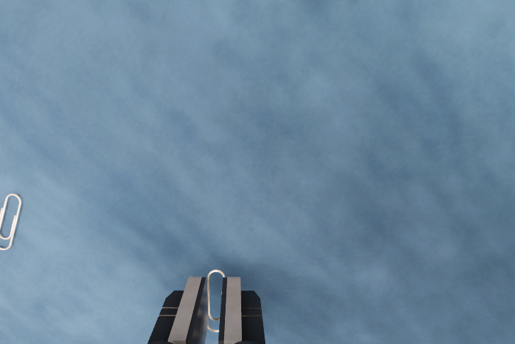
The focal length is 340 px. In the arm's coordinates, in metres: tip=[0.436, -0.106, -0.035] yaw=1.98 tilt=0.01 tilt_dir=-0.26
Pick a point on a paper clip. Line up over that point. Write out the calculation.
Paper clip: pixel (18, 213)
Where the gripper would land: (219, 272)
Error right in the picture ~ -0.086 m
Error up in the picture ~ 0.028 m
Picture right, in the arm's axes = (cos(yaw), sin(yaw)) = (cos(1.98), sin(1.98)) = (-0.398, 0.917)
Picture up, in the arm's axes = (-sin(yaw), cos(yaw)) = (-0.917, -0.398)
Move = error right * picture right + error up * picture up = -0.086 * (-0.398, 0.917) + 0.028 * (-0.917, -0.398) = (0.009, -0.090) m
Target = tip + move = (0.436, -0.106) + (0.009, -0.090) = (0.445, -0.196) m
Length of the move = sqrt(0.009**2 + (-0.090)**2) = 0.090 m
Lined up before moving (within 0.02 m)? 0.090 >= 0.02, so no
